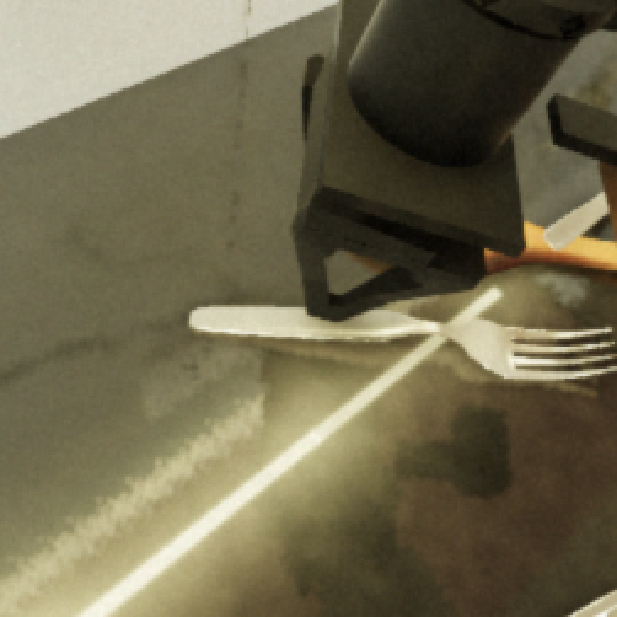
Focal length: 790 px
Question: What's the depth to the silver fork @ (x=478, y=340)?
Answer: ~357 millimeters

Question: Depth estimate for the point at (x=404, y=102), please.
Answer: ~226 millimeters

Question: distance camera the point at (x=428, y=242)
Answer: ~253 millimeters

